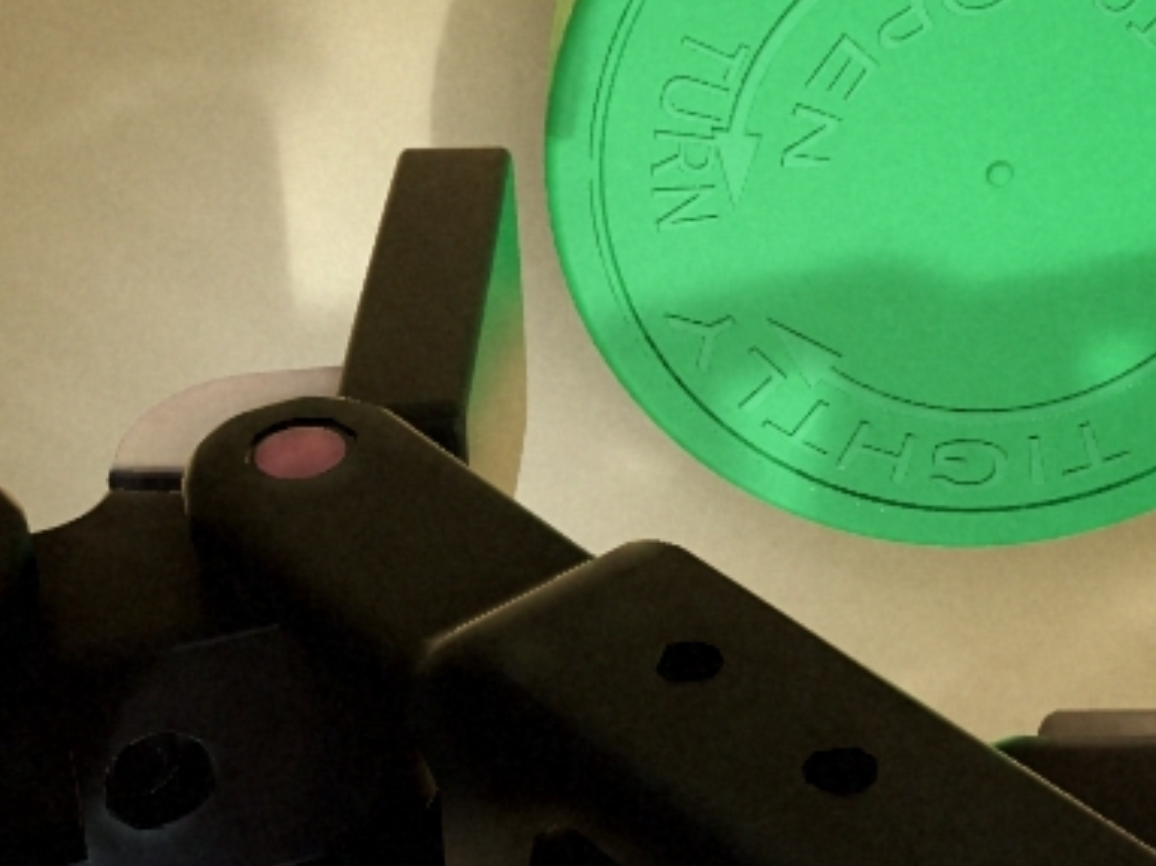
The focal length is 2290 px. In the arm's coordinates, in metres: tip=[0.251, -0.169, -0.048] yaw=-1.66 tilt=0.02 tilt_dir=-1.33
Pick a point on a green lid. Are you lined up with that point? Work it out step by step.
Green lid: pixel (1033, 243)
Going straight down, the gripper lands at: (1091, 164)
Gap right in the picture ≈ -0.003 m
Gap up in the picture ≈ -0.007 m
Picture right, in the arm's axes = (cos(yaw), sin(yaw)) = (cos(-1.66), sin(-1.66)) = (-0.089, -0.996)
Picture up, in the arm's axes = (-sin(yaw), cos(yaw)) = (0.996, -0.089)
Move = gap right × picture right + gap up × picture up = -0.003 × (-0.089, -0.996) + (-0.007) × (0.996, -0.089) = (-0.007, 0.004) m
Goal = tip + move = (0.251, -0.169) + (-0.007, 0.004) = (0.244, -0.165) m
Distance to move = √((-0.007)² + 0.004²) = 0.008 m
Lined up (within 0.02 m)? 0.008 < 0.02, so yes
